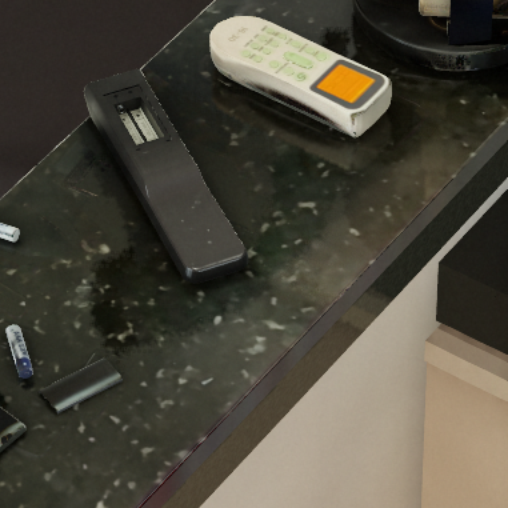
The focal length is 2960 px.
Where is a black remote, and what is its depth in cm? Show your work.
Position in the image: (168, 192)
Edge pixels: (135, 193), (193, 160)
Span in pixels = sqrt((193 - 135)^2 + (193 - 160)^2) = 67 px
Actual span: about 4.8 cm
Depth = focal length * actual span / span in pixels = 2960 * 4.8 / 67 = 212.1 cm
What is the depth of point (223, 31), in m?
2.216
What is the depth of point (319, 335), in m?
2.059
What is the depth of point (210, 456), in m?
1.995
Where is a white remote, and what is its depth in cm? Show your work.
Position in the image: (283, 74)
Edge pixels: (210, 32), (383, 113)
Span in pixels = sqrt((383 - 210)^2 + (113 - 32)^2) = 191 px
Actual span: about 14.8 cm
Depth = focal length * actual span / span in pixels = 2960 * 14.8 / 191 = 229.4 cm
